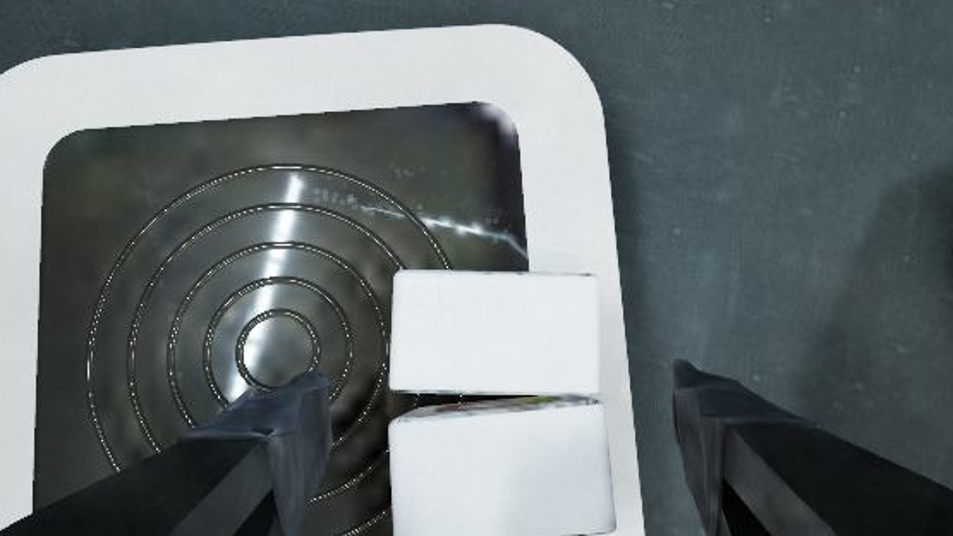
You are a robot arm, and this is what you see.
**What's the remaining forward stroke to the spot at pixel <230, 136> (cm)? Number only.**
5.5

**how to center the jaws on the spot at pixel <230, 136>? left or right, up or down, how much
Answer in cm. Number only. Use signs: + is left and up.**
(6.3, 2.8)

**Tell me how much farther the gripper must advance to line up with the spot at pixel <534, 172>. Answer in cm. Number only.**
5.0

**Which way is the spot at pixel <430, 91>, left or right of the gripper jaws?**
left

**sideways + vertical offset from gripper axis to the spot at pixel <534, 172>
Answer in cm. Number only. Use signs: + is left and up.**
(-0.8, 2.1)

